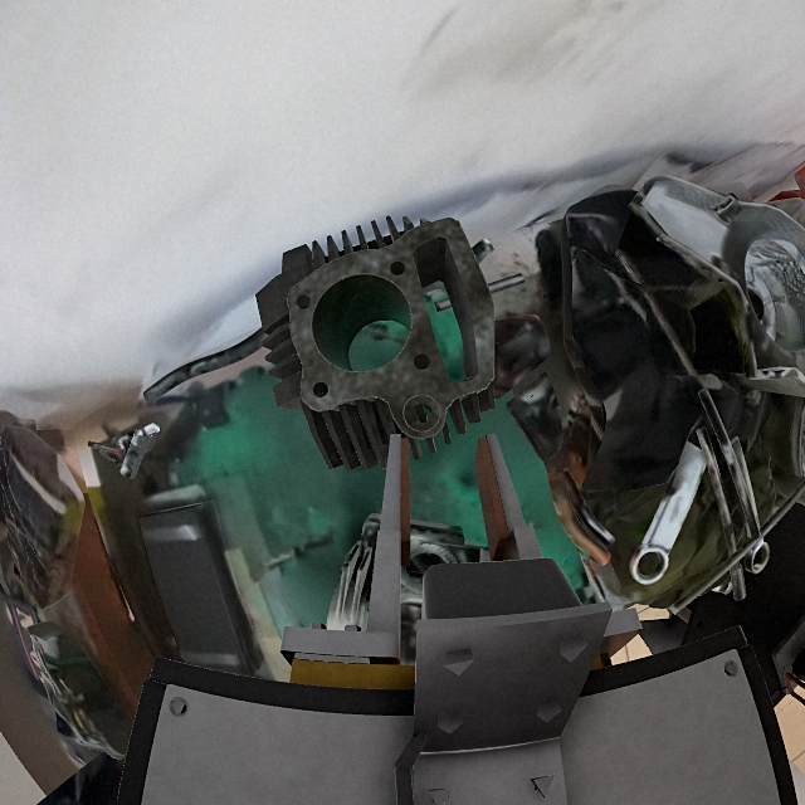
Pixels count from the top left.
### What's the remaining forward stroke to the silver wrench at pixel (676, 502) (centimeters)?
Around 4.3cm

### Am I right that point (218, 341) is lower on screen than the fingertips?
No

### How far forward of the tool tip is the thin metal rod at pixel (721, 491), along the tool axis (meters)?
Around 0.038m

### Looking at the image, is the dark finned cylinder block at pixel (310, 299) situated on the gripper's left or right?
Left

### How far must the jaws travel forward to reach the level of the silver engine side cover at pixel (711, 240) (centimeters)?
Around 10.9cm

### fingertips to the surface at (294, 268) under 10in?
Yes

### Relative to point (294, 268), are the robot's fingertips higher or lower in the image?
Lower

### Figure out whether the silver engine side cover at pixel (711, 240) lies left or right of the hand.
Right

